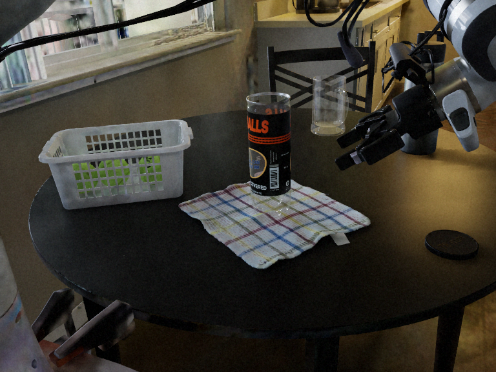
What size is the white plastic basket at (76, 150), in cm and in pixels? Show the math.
True size ≈ 24.9 cm
Edges: (51, 171), (183, 157)
Size in the image = √((183 - 51)² + (171 - 157)²) = 133 px
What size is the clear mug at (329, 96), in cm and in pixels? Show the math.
True size ≈ 17.4 cm
Edges: (328, 136), (331, 74)
Size in the image = √((331 - 328)² + (136 - 74)²) = 62 px
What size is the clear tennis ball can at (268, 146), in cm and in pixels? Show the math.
True size ≈ 21.2 cm
Edges: (268, 92), (268, 212)
Size in the image = 212 - 92 = 120 px
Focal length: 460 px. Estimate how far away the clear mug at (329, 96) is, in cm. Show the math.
Distance from the camera = focal length · true size / size in the image = 460 · 17.4 / 62 = 129.1 cm
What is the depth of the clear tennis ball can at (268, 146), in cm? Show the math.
Distance from the camera = focal length · true size / size in the image = 460 · 21.2 / 120 = 81.3 cm
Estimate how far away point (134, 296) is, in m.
0.65
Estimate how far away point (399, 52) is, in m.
0.66
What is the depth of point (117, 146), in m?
1.25
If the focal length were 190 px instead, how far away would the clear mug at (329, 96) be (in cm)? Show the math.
Distance from the camera = focal length · true size / size in the image = 190 · 17.4 / 62 = 53.3 cm
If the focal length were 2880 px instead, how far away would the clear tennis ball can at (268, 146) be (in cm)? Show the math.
Distance from the camera = focal length · true size / size in the image = 2880 · 21.2 / 120 = 508.8 cm
